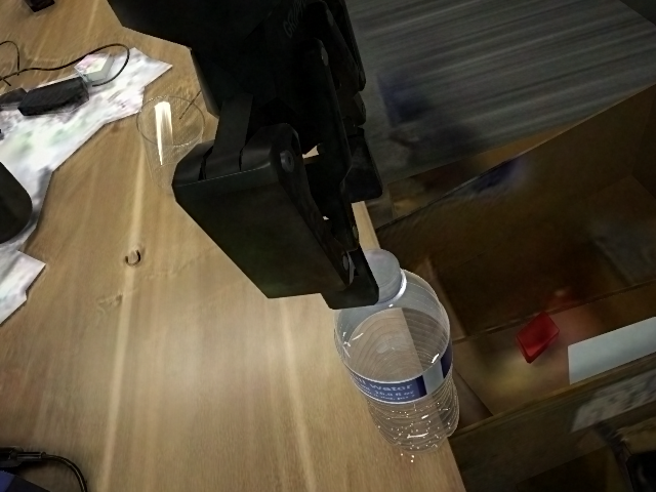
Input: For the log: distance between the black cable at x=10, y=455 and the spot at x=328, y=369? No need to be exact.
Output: About 29 centimeters, straight-line.
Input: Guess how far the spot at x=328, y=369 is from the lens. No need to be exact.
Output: Approximately 45 centimeters.
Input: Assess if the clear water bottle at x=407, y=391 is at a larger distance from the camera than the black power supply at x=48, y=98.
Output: no
